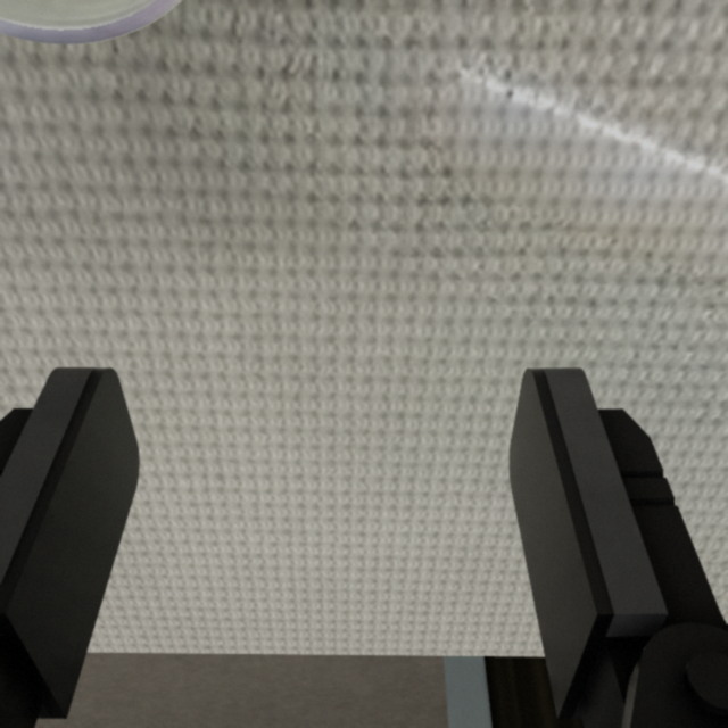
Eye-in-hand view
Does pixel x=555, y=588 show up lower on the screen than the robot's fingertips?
Yes.
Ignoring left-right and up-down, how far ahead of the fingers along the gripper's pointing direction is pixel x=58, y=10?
About 8.7cm.
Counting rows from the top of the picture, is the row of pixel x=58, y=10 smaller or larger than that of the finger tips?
Smaller.
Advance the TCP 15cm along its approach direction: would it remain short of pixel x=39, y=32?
No.
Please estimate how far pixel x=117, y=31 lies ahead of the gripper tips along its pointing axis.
About 7.9cm.
